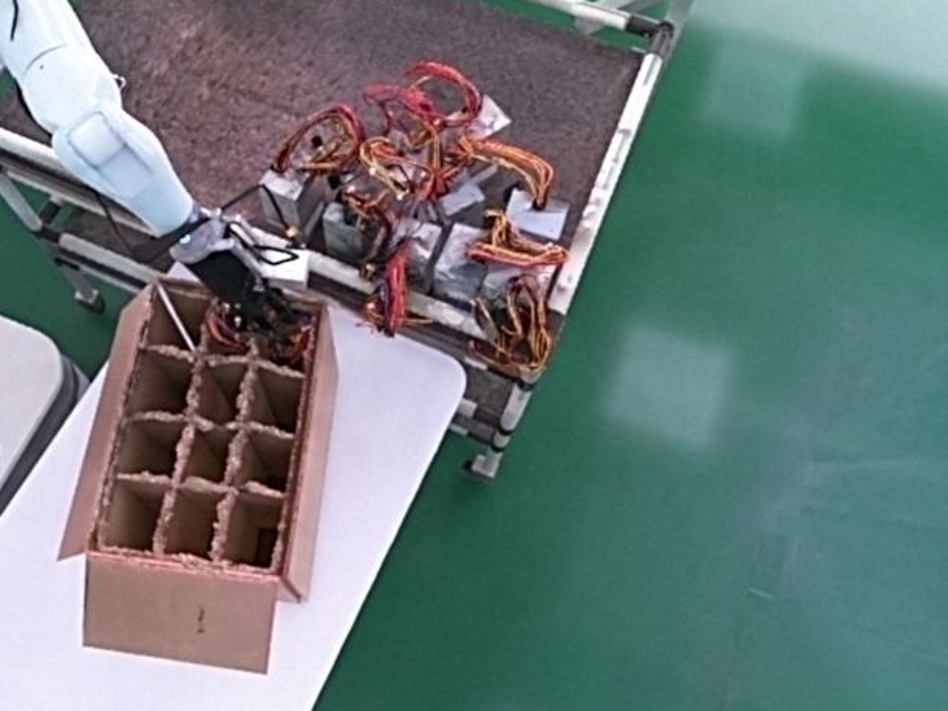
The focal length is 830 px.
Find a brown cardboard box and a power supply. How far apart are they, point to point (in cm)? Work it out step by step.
Brown cardboard box: pixel (194, 496), depth ~ 119.3 cm
Power supply: pixel (537, 212), depth ~ 121.7 cm
Difference across the image ~ 64.5 cm
Depth difference = 121.7 - 119.3 = 2.4 cm
Distance = sqrt(difference across the image**2 + depth difference**2) = sqrt(64.5**2 + 2.4**2) = 64.5 cm
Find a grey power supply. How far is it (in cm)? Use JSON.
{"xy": [475, 251], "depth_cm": 112.9}
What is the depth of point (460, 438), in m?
1.994
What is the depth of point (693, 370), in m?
2.054
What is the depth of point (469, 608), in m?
1.825
